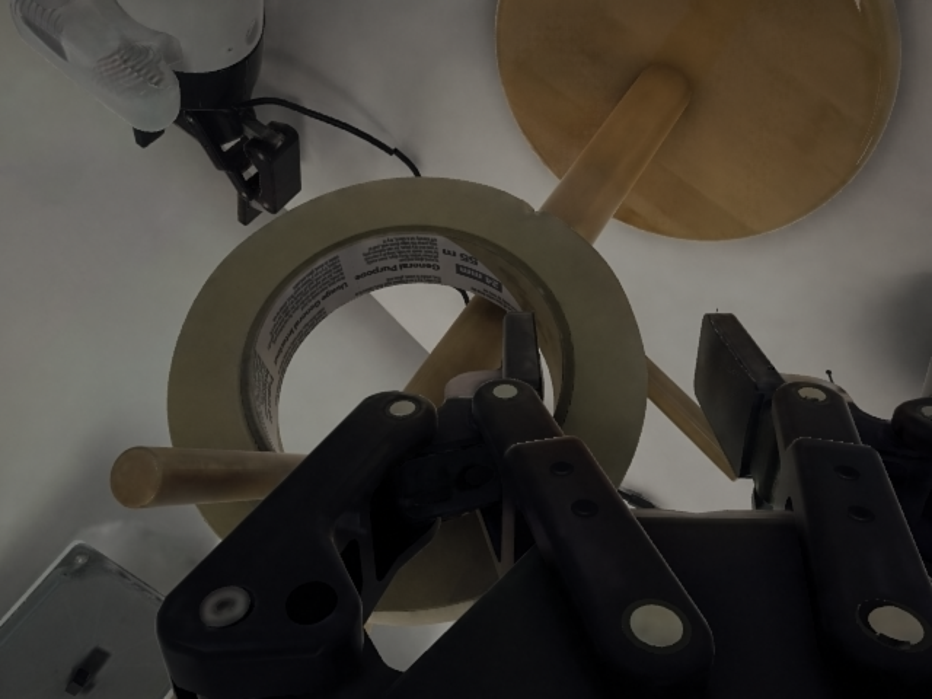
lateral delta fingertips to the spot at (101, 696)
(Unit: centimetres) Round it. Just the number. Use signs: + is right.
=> -25
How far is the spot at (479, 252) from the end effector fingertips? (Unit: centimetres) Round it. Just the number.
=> 4
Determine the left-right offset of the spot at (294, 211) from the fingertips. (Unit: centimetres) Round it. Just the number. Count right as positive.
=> -8
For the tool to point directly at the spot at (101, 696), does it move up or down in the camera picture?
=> down
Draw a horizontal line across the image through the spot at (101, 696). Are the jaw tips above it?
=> yes
